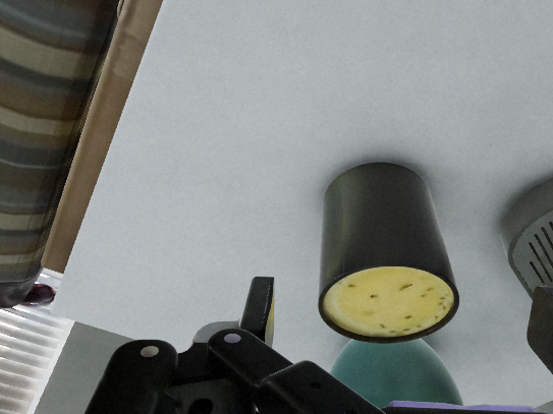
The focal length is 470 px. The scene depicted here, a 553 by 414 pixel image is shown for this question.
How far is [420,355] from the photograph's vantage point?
453 mm

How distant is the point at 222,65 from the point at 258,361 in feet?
0.772

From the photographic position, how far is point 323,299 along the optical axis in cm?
29.7

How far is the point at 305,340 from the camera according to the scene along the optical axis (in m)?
0.527

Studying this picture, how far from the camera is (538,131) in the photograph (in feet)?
1.037

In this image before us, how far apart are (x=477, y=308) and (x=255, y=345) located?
41.4 centimetres

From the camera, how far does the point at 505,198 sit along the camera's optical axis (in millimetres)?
360

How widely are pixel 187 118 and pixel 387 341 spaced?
20.9 centimetres

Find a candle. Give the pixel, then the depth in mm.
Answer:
[383, 233], 286 mm

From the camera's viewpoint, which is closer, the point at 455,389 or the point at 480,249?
the point at 480,249

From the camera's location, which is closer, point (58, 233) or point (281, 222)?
point (281, 222)

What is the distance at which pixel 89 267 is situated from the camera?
460 mm

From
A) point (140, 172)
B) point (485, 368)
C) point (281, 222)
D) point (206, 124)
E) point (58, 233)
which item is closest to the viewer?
point (206, 124)

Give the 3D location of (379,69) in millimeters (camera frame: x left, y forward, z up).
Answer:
(-65, 294, 87)

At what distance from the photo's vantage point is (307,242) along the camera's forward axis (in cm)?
41.3

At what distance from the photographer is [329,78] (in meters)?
0.302

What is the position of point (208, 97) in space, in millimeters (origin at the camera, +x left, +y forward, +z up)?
(45, 318, 74)

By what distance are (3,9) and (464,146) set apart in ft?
1.109
